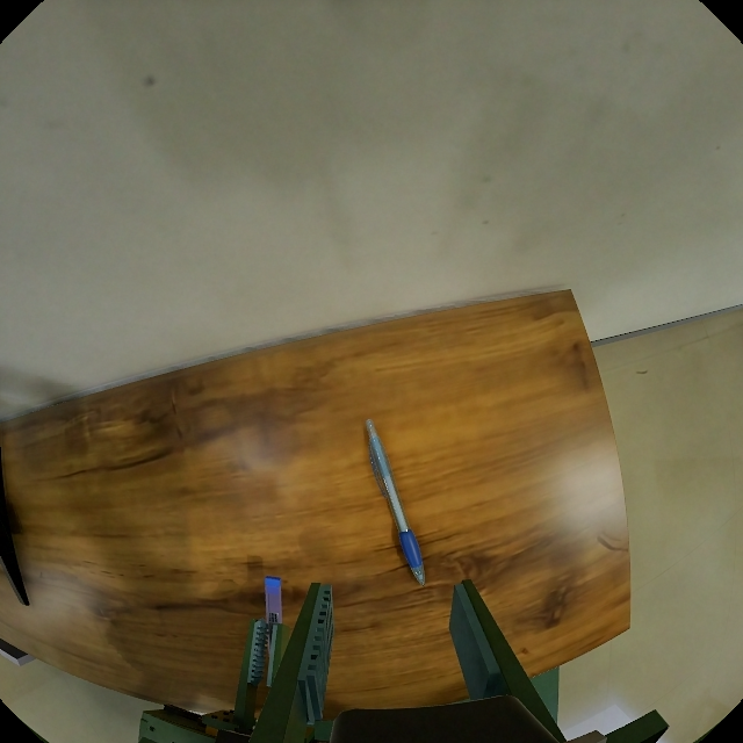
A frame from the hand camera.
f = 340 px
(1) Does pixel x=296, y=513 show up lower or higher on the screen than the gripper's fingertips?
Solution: Pixel x=296, y=513 is higher in the photo.
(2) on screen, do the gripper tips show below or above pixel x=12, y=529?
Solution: The gripper tips appear below pixel x=12, y=529 in the picture.
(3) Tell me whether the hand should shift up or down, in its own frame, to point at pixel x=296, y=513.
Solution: For pointing at pixel x=296, y=513, the required vertical shift in the gripper frame is down.
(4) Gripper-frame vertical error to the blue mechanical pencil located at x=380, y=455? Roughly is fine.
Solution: It's 0.03 m up.
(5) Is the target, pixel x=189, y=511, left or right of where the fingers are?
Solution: From what I can see, left.
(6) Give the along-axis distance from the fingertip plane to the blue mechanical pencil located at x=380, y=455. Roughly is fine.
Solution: Around 0.13 m to go.
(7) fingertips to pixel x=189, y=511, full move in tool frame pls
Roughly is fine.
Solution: The gripper should go 0.16 m left, 0.03 m down and 0.13 m forward.
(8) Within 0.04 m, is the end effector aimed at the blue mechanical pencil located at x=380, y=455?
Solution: Yep.
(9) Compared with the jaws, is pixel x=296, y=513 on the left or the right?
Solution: Hmm, left.
